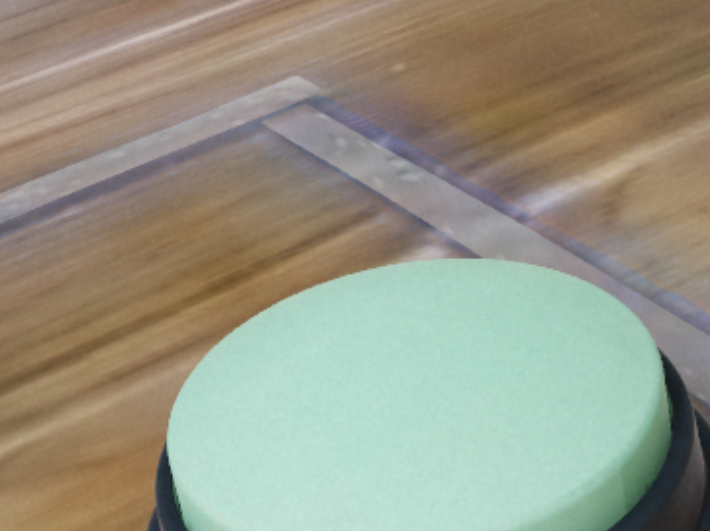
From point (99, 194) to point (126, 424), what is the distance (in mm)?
100

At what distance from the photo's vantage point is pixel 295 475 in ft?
0.64

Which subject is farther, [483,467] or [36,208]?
[36,208]

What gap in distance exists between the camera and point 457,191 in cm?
33.6

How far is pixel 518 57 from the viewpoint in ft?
1.29

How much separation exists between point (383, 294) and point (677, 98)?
159mm

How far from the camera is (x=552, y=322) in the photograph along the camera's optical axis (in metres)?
0.21

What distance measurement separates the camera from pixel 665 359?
0.22 meters

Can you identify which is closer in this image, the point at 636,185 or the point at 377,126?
the point at 636,185

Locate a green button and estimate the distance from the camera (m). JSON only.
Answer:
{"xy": [355, 522], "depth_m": 0.188}

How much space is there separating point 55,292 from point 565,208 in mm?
110

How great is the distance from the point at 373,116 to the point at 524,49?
4.7 cm

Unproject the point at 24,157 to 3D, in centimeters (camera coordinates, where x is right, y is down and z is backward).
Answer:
(-8.5, -2.8, -39.4)

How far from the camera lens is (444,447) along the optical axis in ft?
0.63

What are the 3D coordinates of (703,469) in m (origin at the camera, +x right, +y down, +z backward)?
(0.048, 0.028, -0.213)

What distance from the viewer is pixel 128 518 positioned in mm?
255

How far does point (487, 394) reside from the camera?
0.647ft

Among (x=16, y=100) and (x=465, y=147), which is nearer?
(x=465, y=147)
